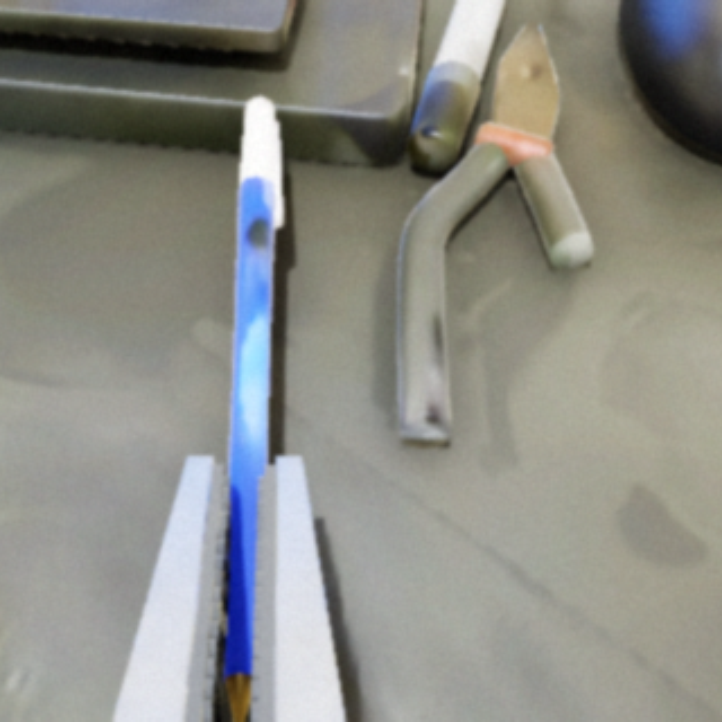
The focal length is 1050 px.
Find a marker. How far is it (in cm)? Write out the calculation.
Position in the image: (461, 39)
Edges: (447, 27), (493, 41)
Span in pixels = sqrt((493 - 447)**2 + (41 - 27)**2) = 48 px
Real span ~ 1.4 cm
Depth = focal length * real span / span in pixels = 1050 * 1.4 / 48 = 30.6 cm
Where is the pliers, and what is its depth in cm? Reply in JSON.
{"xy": [447, 201], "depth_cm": 26.4}
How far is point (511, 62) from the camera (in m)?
0.305
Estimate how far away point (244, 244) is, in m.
0.233
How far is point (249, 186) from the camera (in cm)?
24.5
